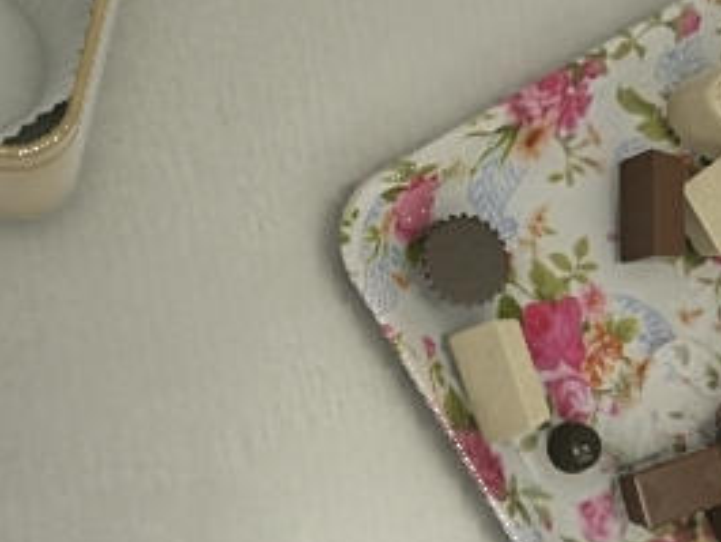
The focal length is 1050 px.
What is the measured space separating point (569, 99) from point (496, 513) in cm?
13.6

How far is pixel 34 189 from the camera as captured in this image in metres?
0.272

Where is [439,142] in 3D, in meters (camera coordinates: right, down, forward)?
(0.025, -0.038, 0.325)

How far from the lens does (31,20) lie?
1.011 feet

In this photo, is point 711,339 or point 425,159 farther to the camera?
point 711,339

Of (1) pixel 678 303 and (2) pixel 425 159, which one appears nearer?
(2) pixel 425 159

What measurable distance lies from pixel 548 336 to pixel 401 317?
0.053m

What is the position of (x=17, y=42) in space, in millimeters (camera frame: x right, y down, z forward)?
(-92, -61, 307)

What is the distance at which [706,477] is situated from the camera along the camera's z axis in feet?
1.073

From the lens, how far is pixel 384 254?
324 millimetres

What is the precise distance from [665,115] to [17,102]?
0.206 m

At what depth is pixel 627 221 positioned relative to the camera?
1.129 ft

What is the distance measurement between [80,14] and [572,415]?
0.184 meters

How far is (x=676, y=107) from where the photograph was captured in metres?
0.356

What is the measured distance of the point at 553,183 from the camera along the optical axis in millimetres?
346

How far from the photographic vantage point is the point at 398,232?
1.076 ft
